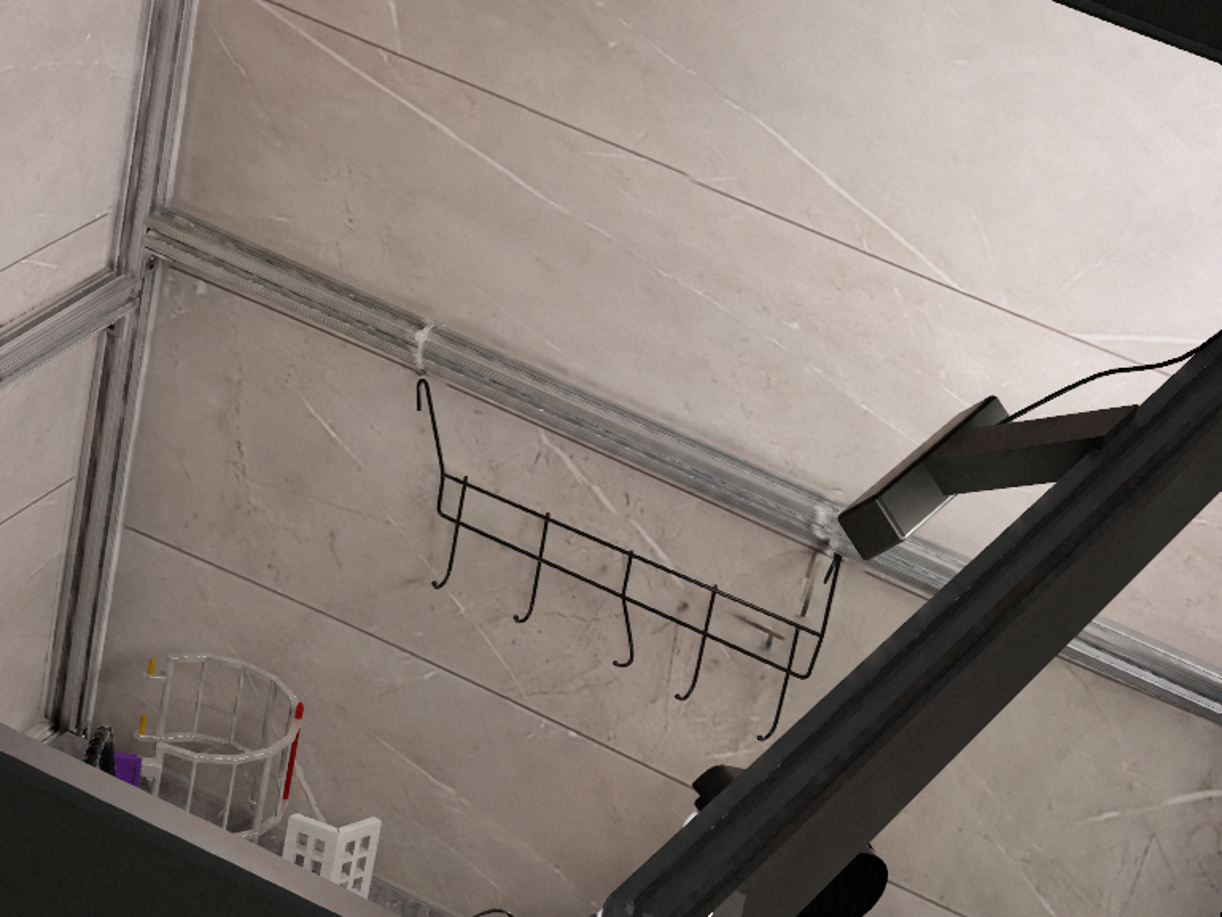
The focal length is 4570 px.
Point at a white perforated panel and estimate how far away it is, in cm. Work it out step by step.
Position in the image: (334, 849)
Opposite edges: (284, 842), (375, 858)
Size in pixels = sqrt((375 - 284)^2 + (858 - 842)^2) = 92 px
Real size: about 7.6 cm
Distance = focal length * real size / size in pixels = 4570 * 7.6 / 92 = 377.5 cm
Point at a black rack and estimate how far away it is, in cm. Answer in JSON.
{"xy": [834, 581], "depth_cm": 347.2}
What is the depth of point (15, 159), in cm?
349.3
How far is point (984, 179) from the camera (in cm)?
329.7
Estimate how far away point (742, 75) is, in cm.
336.5
